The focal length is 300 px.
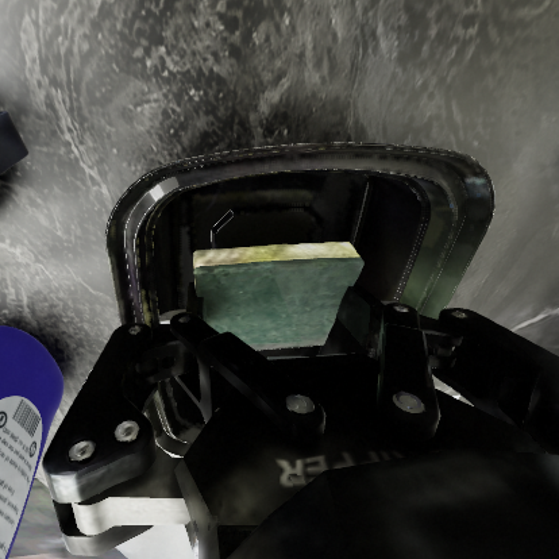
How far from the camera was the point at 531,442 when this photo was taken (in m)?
0.085

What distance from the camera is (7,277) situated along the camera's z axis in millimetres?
145

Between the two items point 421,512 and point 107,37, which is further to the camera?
point 107,37

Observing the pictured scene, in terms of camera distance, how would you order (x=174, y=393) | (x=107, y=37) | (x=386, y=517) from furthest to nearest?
(x=174, y=393) → (x=107, y=37) → (x=386, y=517)

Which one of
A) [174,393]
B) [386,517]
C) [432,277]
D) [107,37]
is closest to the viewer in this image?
[386,517]

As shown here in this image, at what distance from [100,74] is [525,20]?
17.7 cm

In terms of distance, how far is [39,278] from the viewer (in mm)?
152

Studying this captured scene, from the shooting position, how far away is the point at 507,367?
0.116m

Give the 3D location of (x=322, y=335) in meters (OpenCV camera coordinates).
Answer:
(0.016, 0.030, 0.189)

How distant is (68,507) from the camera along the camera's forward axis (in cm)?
6.4

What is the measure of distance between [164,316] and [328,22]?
0.450 ft

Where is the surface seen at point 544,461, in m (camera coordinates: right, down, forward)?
(0.029, 0.021, 0.047)

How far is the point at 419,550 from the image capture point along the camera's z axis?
0.036 meters

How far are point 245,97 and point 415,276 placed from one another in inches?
4.67

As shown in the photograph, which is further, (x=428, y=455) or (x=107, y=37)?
(x=107, y=37)

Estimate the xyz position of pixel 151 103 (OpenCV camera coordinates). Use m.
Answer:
(-0.059, -0.079, 0.117)

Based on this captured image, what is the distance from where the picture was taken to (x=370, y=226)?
184 mm

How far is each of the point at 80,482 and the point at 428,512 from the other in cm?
6.1

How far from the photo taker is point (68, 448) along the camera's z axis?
59mm

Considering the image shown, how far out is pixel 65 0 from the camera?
8.7cm

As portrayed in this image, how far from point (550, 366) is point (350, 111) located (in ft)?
0.386

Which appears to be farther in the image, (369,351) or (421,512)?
(369,351)

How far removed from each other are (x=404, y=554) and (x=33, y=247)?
0.190 metres
